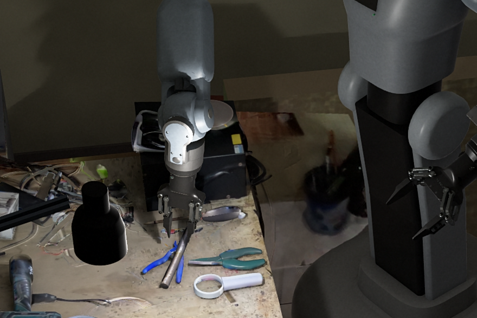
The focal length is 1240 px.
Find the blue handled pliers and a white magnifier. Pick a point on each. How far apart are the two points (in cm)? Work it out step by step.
Blue handled pliers: pixel (162, 260), depth ~ 253.2 cm
White magnifier: pixel (211, 290), depth ~ 245.4 cm
Difference in the image plane ~ 11.2 cm
Depth difference = 253.2 - 245.4 = 7.8 cm
Straight-line distance = sqrt(difference in the image plane**2 + depth difference**2) = sqrt(11.2**2 + 7.8**2) = 13.6 cm
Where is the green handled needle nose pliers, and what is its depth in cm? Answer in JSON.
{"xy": [231, 256], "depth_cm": 252.9}
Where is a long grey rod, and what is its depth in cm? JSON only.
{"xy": [184, 238], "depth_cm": 255.7}
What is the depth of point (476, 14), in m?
3.710
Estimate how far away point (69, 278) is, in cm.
251.4
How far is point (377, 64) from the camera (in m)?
2.441
